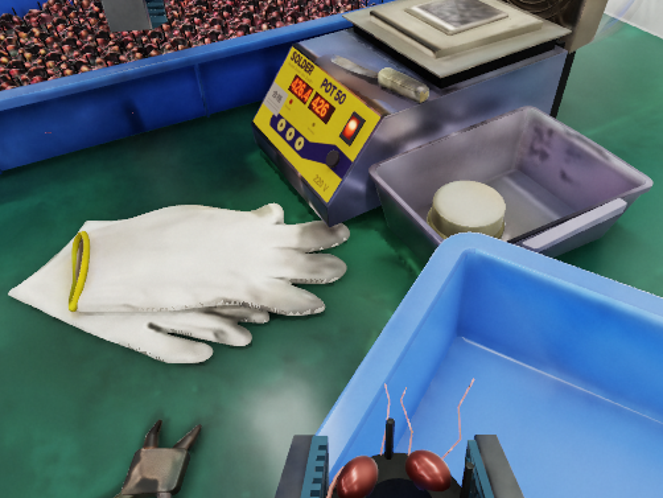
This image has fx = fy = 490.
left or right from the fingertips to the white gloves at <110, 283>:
left
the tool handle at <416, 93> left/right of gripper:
right
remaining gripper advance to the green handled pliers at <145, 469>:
10.9 cm
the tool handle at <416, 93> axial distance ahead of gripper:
25.4 cm
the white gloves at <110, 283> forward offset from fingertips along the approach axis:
20.7 cm
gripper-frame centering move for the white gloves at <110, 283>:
left by 18.4 cm / down by 1.3 cm
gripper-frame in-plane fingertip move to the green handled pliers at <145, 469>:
left by 12.5 cm / down by 8.4 cm
